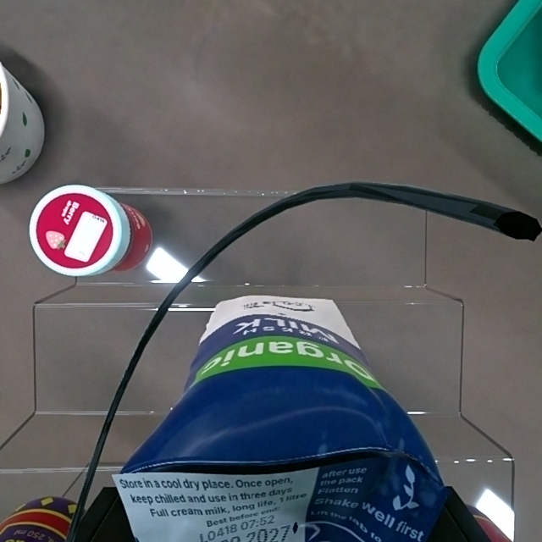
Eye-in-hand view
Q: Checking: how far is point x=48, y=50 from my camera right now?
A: It's 359mm away.
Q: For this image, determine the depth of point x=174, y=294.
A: Looks like 46mm.
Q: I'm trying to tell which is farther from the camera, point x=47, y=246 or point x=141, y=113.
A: Point x=141, y=113 is more distant.
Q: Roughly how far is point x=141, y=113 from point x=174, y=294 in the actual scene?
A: They're about 360mm apart.
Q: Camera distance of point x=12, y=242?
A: Looks like 360mm.
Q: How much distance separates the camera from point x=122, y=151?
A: Roughly 363mm.
